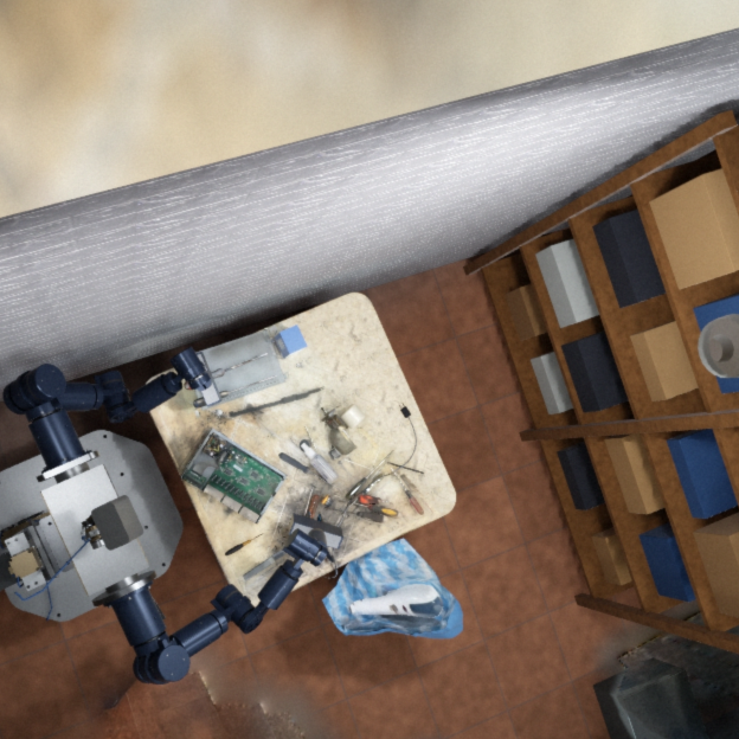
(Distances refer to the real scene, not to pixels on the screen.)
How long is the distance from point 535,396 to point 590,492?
0.438 meters

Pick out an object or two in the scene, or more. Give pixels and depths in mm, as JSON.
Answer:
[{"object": "green circuit board", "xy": [244, 495], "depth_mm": 3187}, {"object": "grey mechanical component", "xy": [345, 448], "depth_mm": 3229}]

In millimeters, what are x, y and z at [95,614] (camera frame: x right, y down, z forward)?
(-1005, 898, 3704)

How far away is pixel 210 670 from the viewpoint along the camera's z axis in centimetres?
377.9

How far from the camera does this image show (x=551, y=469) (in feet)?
13.187

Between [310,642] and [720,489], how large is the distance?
166.5cm

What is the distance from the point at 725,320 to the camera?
5.402 feet

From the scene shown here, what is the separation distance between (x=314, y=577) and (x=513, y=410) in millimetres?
1319

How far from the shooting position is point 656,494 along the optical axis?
3.510m

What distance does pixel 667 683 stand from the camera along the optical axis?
3929 mm

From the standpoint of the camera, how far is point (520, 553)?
4.109 m

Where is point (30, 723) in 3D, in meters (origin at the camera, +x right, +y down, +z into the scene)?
(-1.213, 1.265, 3.618)

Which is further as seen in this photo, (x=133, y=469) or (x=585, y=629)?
(x=585, y=629)

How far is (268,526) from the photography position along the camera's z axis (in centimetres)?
320.4

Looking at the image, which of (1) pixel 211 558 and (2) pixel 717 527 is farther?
(1) pixel 211 558

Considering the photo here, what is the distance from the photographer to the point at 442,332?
412.1 cm

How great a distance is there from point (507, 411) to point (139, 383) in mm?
1491

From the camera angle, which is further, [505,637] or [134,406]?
[505,637]
